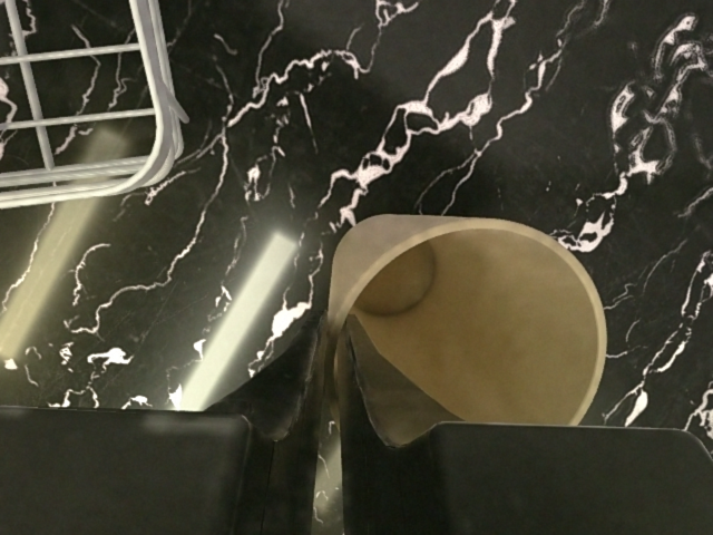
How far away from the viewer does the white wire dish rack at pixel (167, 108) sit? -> 14.2 centimeters.
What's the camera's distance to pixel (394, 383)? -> 9.0 centimeters.
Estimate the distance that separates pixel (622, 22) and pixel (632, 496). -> 31.1 centimeters.
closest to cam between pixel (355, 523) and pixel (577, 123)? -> Pixel (355, 523).
